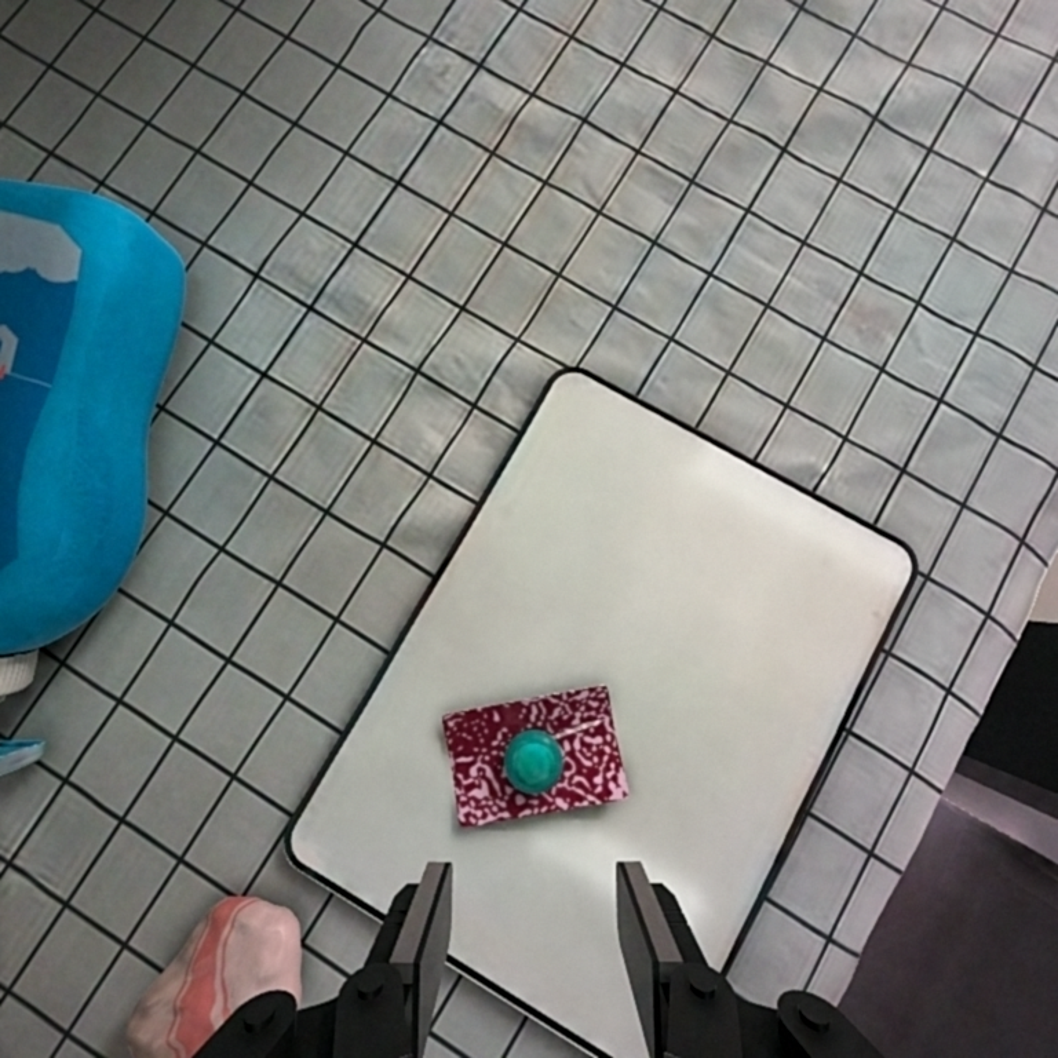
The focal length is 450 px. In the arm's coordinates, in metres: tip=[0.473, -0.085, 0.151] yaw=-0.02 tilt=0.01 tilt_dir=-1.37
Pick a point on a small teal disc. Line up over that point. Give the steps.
Small teal disc: pixel (536, 761)
Spot straight below the gripper: (531, 766)
Offset right in the picture: about 0.002 m
Offset up in the picture: about 0.002 m
Picture right, in the arm's axes = (cos(yaw), sin(yaw)) = (cos(-0.02), sin(-0.02)) = (1.000, -0.020)
Picture up, in the arm's axes = (-sin(yaw), cos(yaw)) = (0.020, 1.000)
Move = offset right * picture right + offset up * picture up = 0.002 * (1.000, -0.020) + 0.002 * (0.020, 1.000) = (0.002, 0.002) m
Goal = tip + move = (0.473, -0.085) + (0.002, 0.002) = (0.475, -0.083) m
Distance to move = sqrt(0.002^2 + 0.002^2) = 0.003 m
Already lined up (within 0.02 m)? 0.003 < 0.02, so yes
